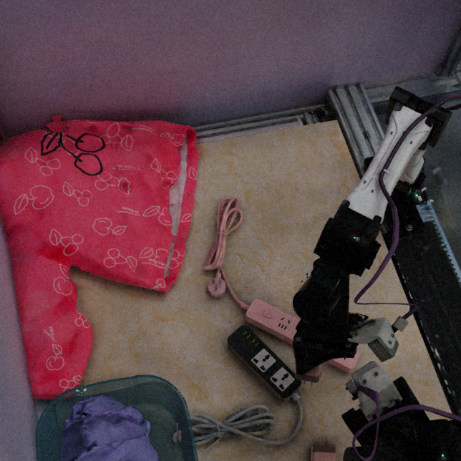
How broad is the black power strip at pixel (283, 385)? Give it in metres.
0.06 m.
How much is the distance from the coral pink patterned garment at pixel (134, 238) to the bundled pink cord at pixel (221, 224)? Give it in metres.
0.17 m.
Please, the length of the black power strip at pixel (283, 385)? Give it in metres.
0.17 m.
